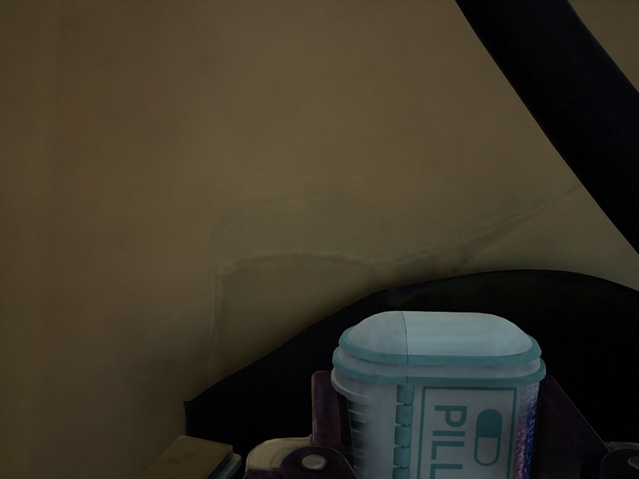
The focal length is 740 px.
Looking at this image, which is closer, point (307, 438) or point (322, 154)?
point (307, 438)

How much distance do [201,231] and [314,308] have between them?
0.171 feet

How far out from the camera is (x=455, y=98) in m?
0.270

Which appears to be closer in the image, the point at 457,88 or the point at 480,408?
the point at 480,408

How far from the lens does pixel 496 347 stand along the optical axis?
0.148m

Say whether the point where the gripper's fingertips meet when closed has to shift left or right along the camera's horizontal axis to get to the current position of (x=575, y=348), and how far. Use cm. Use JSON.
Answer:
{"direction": "right", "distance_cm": 6.6}

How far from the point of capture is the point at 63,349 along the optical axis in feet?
0.937

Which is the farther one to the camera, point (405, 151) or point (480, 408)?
point (405, 151)

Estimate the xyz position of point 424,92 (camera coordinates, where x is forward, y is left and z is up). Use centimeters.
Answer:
(26.9, -3.8, 5.4)

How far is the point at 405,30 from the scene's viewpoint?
0.265 meters

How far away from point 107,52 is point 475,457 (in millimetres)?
191

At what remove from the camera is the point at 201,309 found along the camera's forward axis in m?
0.284

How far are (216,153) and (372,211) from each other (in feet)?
0.203

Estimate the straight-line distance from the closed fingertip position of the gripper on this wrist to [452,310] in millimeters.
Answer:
107

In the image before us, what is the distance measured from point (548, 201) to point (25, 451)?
0.743 ft

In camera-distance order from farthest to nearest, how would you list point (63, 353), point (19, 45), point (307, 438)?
point (63, 353) → point (19, 45) → point (307, 438)

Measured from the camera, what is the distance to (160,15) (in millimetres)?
262

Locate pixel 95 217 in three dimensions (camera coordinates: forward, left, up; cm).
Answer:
(27.6, 8.4, 0.8)

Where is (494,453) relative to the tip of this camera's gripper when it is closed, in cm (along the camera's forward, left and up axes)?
(-1.9, -1.1, -0.5)

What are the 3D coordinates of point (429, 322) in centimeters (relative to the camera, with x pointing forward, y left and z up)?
(15.2, -2.3, -1.7)

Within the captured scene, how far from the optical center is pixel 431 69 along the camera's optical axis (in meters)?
0.268

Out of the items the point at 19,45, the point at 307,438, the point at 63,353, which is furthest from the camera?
the point at 63,353

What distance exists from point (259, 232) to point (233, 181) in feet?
0.070

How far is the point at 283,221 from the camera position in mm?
278

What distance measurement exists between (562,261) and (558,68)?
0.836ft

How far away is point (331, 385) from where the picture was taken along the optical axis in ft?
0.513

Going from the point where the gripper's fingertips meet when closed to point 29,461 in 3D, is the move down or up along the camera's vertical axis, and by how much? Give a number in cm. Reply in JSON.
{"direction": "down", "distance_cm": 4.9}
